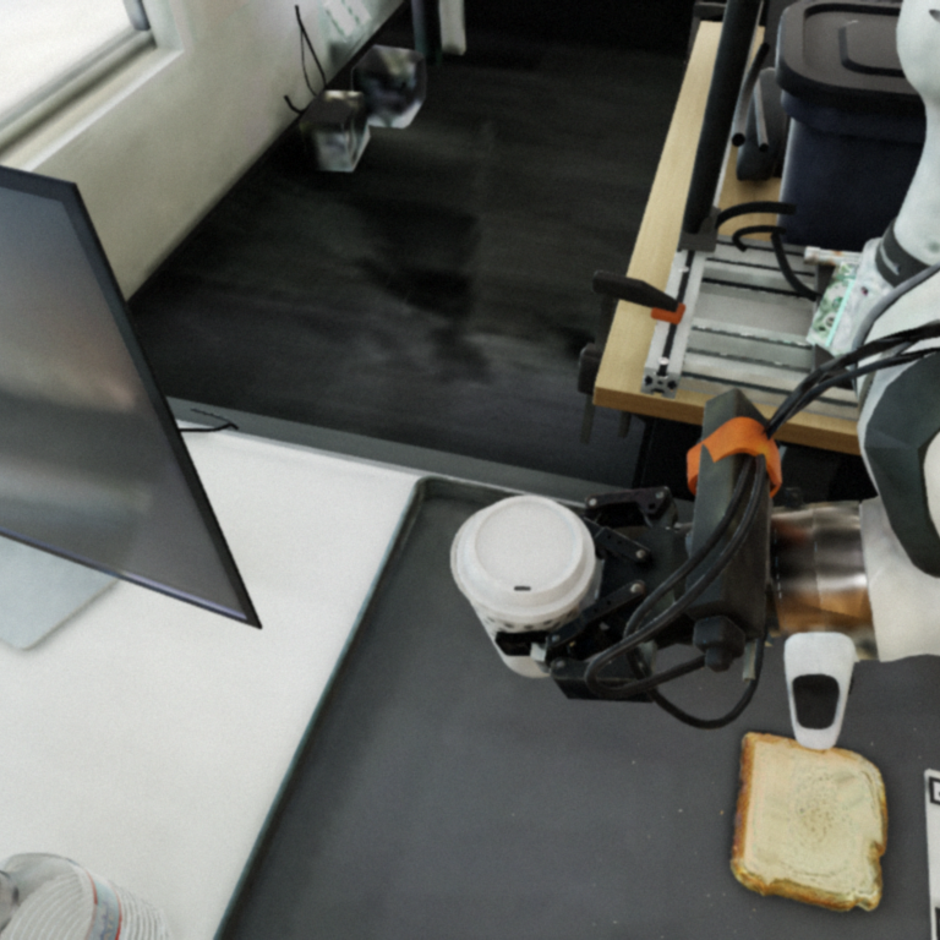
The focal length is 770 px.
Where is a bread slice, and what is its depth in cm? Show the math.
Pixel: (804, 843)
Endpoints: (820, 905), (837, 766)
Size in the image = sqrt((837 - 820)^2 + (905 - 766)^2) = 140 px
Physical size: about 9.5 cm
Depth = focal length * physical size / size in the image = 770 * 9.5 / 140 = 52.2 cm
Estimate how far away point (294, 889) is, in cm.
51.3
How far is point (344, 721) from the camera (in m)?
0.59
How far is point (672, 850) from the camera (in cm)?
52.9
